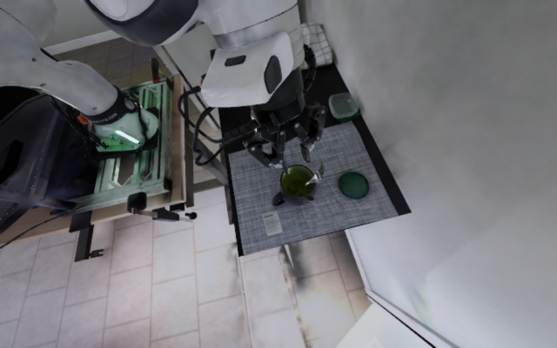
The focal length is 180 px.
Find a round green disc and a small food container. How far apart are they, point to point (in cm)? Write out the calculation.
Round green disc: at (356, 184), depth ≈ 52.7 cm
Small food container: at (348, 106), depth ≈ 62.7 cm
Gap across the image ≈ 27.5 cm
Depth gap = 62.7 − 52.7 = 10.0 cm
Distance = √(gap across the image² + depth gap²) = √(27.5² + 10.0²) = 29.3 cm
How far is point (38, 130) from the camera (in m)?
0.560
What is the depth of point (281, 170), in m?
0.569
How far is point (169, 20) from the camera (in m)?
0.144
